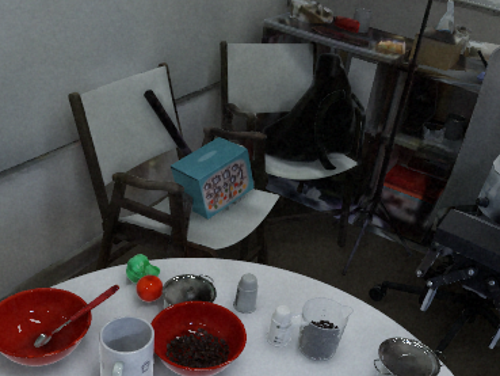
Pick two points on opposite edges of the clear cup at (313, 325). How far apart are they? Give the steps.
True size ≈ 10.7 cm
Edges: (302, 353), (325, 297)
Size in pixels = √((325 − 302)² + (353 − 297)²) = 61 px
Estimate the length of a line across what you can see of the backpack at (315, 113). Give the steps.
True size ≈ 45.1 cm
Edges: (310, 162), (323, 53)
Size in pixels = √((323 − 310)² + (162 − 53)²) = 110 px
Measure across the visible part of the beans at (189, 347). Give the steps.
True size ≈ 10.5 cm
Edges: (166, 347), (228, 347)
Size in pixels = 228 − 166 = 62 px
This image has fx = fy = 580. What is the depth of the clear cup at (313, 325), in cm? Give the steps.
Depth = focal length × true size ÷ size in pixels = 580 × 10.7 ÷ 61 = 101.7 cm
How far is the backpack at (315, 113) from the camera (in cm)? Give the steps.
Depth = focal length × true size ÷ size in pixels = 580 × 45.1 ÷ 110 = 237.8 cm
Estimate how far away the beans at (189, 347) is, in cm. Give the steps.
Depth = focal length × true size ÷ size in pixels = 580 × 10.5 ÷ 62 = 98.2 cm
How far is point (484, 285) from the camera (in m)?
0.682
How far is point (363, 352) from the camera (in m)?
1.054
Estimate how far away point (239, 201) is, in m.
2.079
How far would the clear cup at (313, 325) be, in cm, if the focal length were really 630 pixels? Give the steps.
Depth = focal length × true size ÷ size in pixels = 630 × 10.7 ÷ 61 = 110.5 cm
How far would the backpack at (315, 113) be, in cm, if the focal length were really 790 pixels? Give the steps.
Depth = focal length × true size ÷ size in pixels = 790 × 45.1 ÷ 110 = 323.9 cm
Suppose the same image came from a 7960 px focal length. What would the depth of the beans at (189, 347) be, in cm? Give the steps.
Depth = focal length × true size ÷ size in pixels = 7960 × 10.5 ÷ 62 = 1348.1 cm
